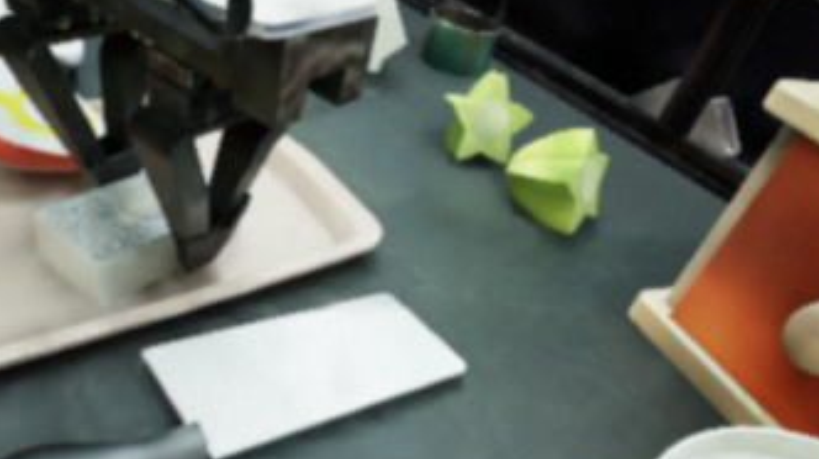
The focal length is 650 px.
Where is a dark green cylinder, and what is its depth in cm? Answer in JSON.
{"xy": [460, 55], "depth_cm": 47.6}
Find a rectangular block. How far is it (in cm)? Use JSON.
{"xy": [85, 240], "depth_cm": 22.4}
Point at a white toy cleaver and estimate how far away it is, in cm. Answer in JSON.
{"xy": [287, 368], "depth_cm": 22.1}
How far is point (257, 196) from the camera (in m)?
0.306
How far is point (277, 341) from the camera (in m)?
0.232
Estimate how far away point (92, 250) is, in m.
0.221
